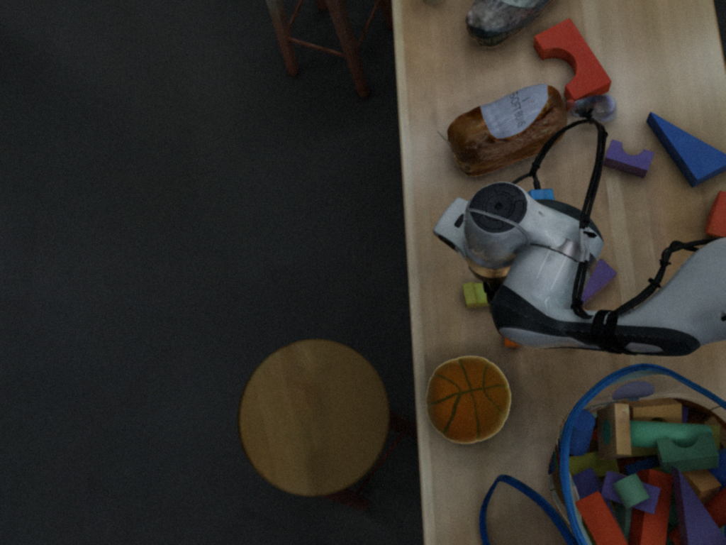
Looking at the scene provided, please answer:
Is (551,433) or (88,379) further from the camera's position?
(88,379)

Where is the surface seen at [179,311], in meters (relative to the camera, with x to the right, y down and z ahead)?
(-0.586, 0.125, 2.557)

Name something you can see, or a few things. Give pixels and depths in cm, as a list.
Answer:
- red arch block (572,51): 146.4 cm
- stool (336,13): 224.6 cm
- orange toy basketball (463,408): 125.3 cm

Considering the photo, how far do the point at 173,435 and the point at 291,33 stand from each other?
1.40 metres

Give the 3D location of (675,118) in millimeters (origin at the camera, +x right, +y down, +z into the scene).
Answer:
(559, -275, 1439)

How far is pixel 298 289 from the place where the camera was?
2.52 metres

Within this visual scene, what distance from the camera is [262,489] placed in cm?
237.3

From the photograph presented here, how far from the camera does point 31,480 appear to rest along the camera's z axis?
2479 millimetres

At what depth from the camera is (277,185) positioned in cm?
262.5

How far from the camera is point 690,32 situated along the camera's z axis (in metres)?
1.48

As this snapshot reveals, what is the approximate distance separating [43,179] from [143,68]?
517mm

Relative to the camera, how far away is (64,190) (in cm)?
273.1

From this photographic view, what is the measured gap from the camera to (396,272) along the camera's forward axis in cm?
249.1

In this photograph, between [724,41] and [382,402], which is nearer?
[382,402]

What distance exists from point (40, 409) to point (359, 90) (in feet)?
4.73

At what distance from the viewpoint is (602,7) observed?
1.52 metres

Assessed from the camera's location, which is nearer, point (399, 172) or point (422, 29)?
point (422, 29)

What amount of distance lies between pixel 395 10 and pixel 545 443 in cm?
87.3
